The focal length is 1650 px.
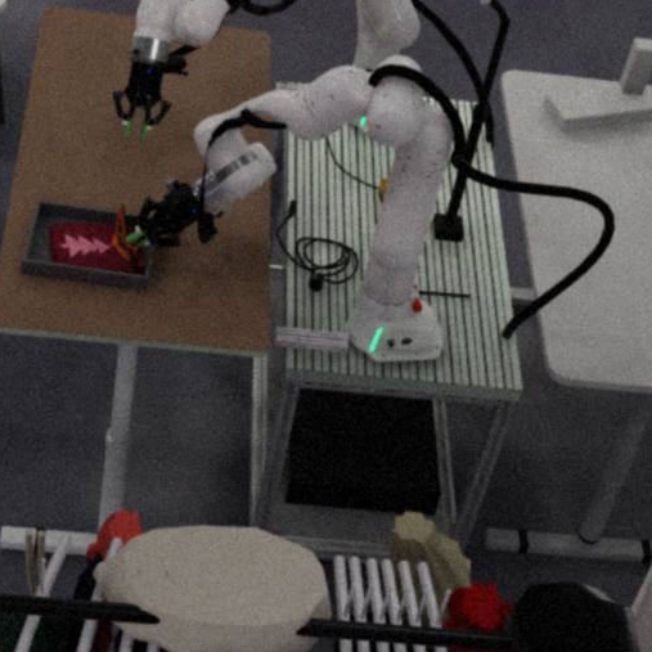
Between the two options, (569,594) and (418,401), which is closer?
(569,594)

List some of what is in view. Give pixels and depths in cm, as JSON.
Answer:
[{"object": "box", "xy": [35, 252], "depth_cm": 364.7}]

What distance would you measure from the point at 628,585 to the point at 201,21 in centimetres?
190.0

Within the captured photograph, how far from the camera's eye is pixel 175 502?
4.38m

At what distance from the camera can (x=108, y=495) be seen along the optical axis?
4.03 metres

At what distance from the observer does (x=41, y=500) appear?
430.8 centimetres

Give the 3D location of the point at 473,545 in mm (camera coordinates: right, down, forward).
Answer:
(395, 588, 4432)

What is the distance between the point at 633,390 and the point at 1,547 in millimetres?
1613

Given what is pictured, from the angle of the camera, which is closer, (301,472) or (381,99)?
(381,99)

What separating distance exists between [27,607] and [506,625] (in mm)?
626

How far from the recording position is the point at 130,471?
4.43 m

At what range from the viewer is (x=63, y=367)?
15.271 ft

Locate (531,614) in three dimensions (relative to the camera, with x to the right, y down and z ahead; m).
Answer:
(0.267, 0.373, 2.152)

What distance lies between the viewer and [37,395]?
14.975 feet

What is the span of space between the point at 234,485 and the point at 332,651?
2.14 meters

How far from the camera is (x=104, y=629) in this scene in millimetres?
2386

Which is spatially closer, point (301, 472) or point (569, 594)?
point (569, 594)

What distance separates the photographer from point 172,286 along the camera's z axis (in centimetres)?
364.7
